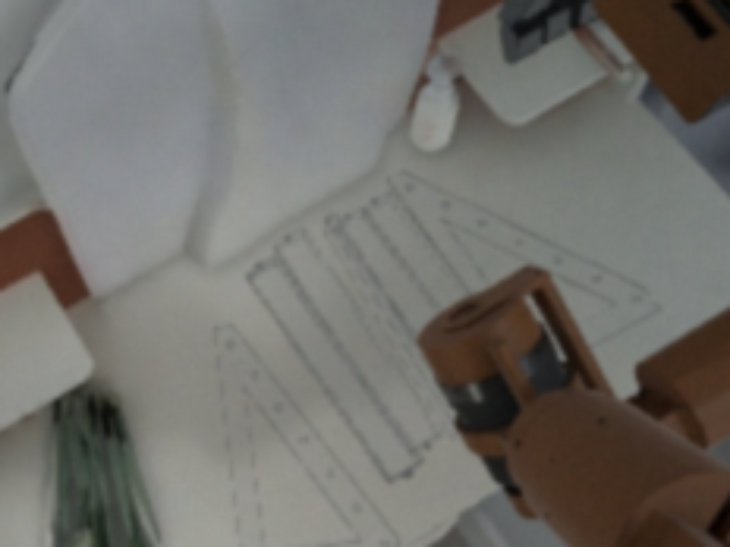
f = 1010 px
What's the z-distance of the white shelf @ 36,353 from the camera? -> 34.4 inches
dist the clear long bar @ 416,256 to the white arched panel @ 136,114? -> 14.1 inches
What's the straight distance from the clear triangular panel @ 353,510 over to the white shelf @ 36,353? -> 12.9 inches
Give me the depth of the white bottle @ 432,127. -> 41.8 inches
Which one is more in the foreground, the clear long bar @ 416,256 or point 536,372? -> point 536,372
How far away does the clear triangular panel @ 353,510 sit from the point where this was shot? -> 36.9 inches
